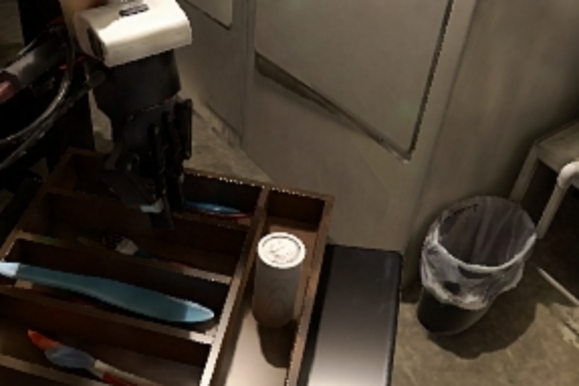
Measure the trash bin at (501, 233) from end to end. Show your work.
Actual span ≈ 35.6 cm
Edges: (448, 335), (495, 196)
Span in pixels = √((495 - 448)² + (335 - 196)²) = 147 px
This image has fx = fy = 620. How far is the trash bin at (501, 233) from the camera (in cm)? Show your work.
Distance = focal length × actual span / span in pixels = 620 × 35.6 / 147 = 150.1 cm
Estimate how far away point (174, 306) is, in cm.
57.3
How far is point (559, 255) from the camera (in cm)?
168.2
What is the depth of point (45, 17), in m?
0.98
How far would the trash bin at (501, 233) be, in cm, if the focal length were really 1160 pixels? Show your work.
Distance = focal length × actual span / span in pixels = 1160 × 35.6 / 147 = 280.9 cm
